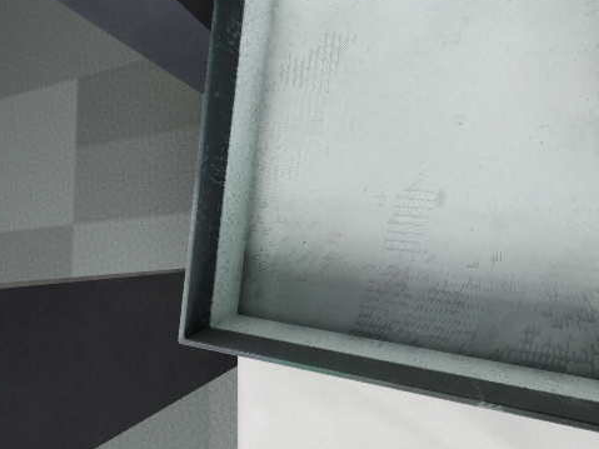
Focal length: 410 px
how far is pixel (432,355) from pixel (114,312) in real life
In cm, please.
29.1 centimeters
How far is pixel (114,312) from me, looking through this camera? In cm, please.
38.8 centimeters
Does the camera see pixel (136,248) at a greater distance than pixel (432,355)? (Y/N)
Y
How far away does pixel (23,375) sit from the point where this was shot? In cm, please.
29.9 centimeters
